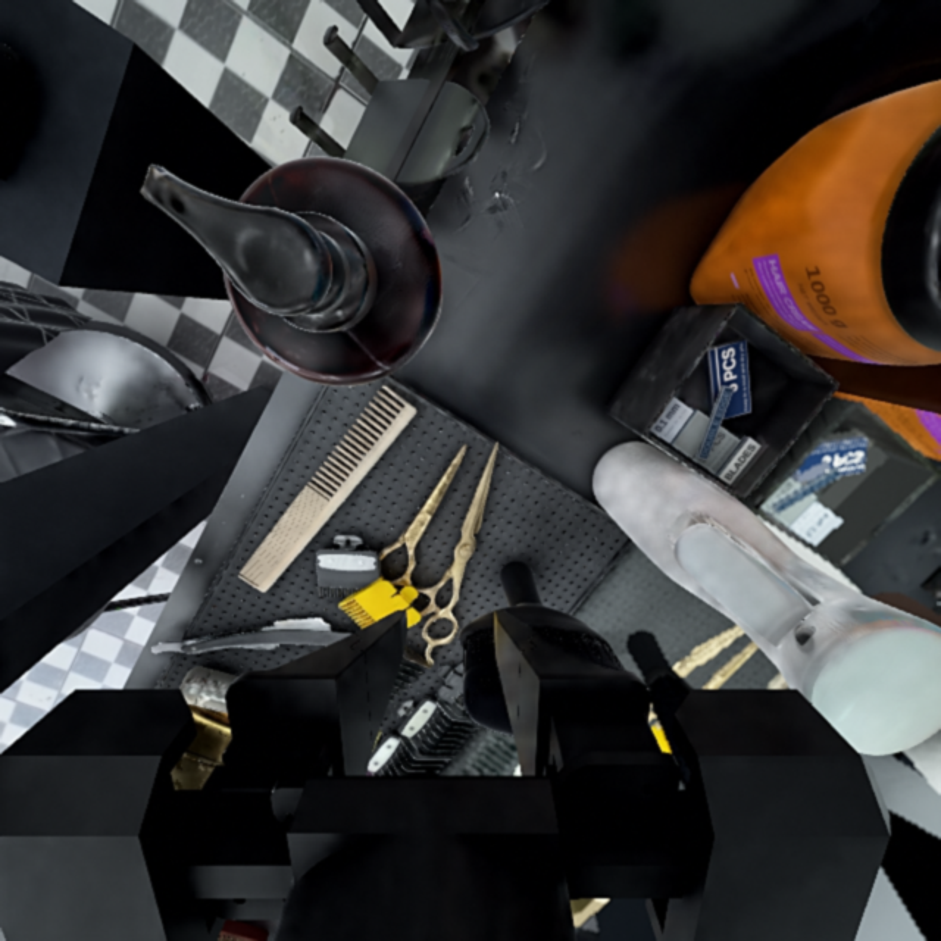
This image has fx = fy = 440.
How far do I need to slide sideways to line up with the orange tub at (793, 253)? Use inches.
5.7 in to the right.

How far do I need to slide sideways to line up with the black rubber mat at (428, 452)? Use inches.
0.8 in to the left.

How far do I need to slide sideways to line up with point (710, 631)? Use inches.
5.6 in to the right.

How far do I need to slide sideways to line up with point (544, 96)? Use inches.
2.0 in to the right.

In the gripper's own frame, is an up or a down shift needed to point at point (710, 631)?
Down.

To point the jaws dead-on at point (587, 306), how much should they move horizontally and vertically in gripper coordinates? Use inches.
3.4 in to the right; 5.4 in up.

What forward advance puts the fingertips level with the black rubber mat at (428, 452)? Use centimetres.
13.8 cm.

